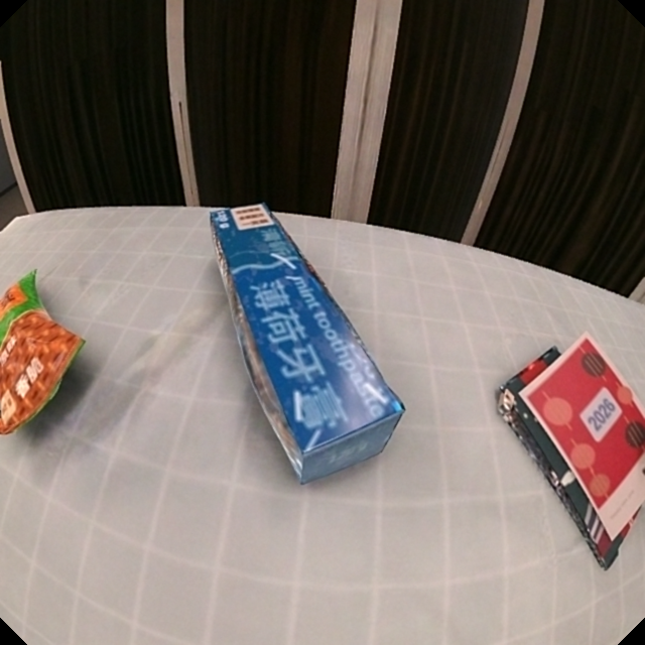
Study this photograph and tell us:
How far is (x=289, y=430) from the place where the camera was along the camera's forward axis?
0.11 meters

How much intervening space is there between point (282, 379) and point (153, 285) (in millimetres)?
181

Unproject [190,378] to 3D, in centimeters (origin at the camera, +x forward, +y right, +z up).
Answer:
(18.0, -8.5, -3.6)

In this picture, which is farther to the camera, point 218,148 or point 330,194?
point 218,148

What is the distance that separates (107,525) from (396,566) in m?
0.16

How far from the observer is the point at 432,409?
17.9 cm

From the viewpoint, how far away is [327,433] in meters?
0.11

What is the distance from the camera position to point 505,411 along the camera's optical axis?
0.568ft

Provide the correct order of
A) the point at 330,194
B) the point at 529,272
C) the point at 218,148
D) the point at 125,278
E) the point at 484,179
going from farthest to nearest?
the point at 484,179 > the point at 218,148 > the point at 330,194 > the point at 529,272 > the point at 125,278

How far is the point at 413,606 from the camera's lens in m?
0.10

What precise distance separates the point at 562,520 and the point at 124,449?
0.28 m

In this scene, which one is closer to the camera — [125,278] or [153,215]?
[125,278]

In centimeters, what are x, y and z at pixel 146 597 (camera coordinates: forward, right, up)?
(8.7, -8.8, -13.7)

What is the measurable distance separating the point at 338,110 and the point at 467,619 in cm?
54.2

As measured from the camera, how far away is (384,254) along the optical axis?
294 millimetres

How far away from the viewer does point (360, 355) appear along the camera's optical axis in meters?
0.14

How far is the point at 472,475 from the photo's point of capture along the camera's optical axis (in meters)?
0.15
